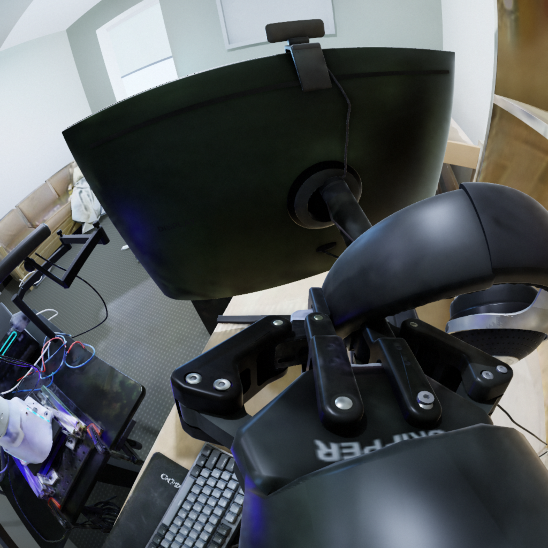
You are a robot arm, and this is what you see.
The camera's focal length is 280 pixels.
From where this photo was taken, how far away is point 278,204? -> Approx. 395 mm
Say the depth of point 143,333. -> Approx. 1642 mm
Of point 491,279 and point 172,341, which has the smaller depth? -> Point 491,279
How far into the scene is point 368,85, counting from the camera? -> Approx. 314 mm
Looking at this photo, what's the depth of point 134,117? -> Approx. 294 mm
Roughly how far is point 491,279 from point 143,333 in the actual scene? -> Approx. 1861 mm
